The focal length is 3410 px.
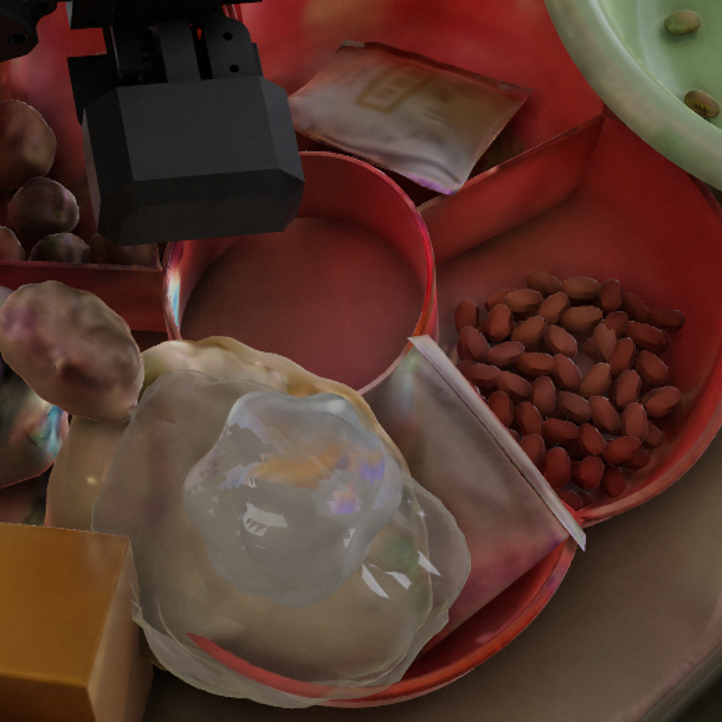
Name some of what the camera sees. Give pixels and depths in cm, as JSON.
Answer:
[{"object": "snack packet", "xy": [433, 113], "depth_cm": 114.8}, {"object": "clear plastic bag", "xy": [346, 590], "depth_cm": 100.3}]

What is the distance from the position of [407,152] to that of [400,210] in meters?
0.020

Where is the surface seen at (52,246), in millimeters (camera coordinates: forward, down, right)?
(1134, -38, -102)

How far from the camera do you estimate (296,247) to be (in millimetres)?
1157

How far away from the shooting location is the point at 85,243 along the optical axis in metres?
1.140

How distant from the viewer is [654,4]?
1.202 metres

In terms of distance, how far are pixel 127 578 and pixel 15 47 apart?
16.0 centimetres

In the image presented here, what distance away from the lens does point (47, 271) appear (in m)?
1.109

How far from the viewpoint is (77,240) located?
113.8cm

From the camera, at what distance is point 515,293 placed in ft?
3.723

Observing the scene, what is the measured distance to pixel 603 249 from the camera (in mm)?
1154

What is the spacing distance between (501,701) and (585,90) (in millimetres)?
213

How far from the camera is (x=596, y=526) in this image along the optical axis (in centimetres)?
111.3

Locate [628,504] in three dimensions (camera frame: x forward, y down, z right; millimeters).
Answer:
(1066, 45, 84)

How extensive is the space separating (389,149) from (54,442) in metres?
0.147
